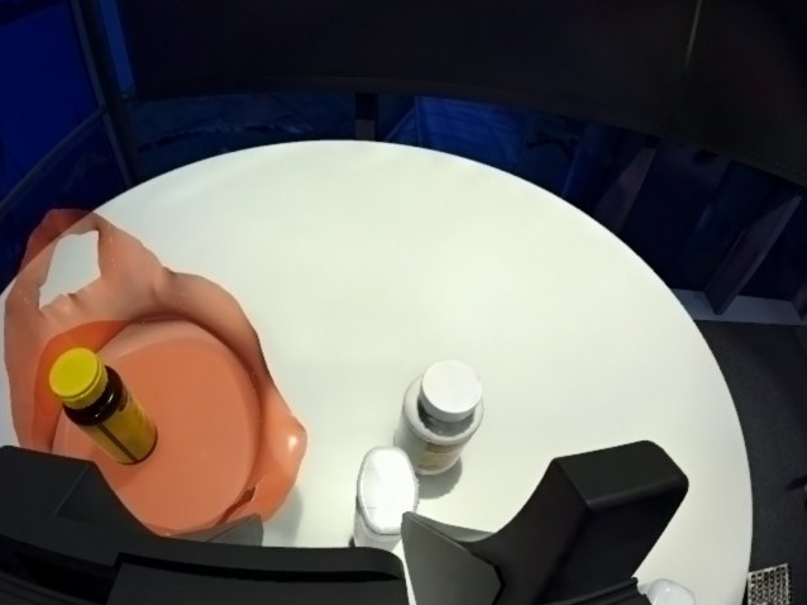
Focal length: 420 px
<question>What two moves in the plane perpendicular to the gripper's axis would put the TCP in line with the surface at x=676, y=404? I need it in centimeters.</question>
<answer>right: 35.0 cm, then down: 9.2 cm</answer>
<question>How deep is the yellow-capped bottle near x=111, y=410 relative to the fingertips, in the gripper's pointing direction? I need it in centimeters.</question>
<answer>10.5 cm</answer>
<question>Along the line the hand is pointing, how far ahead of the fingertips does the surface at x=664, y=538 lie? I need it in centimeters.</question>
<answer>4.4 cm</answer>
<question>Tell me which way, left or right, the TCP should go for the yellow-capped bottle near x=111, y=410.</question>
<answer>left</answer>
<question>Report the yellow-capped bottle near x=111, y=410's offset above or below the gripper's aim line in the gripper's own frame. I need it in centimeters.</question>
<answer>down: 2.9 cm</answer>
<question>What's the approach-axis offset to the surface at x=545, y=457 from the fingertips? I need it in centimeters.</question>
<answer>13.3 cm</answer>
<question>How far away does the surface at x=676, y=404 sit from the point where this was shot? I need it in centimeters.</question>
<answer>33.4 cm</answer>
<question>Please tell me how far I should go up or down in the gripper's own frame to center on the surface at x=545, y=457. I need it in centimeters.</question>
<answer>down: 10.5 cm</answer>
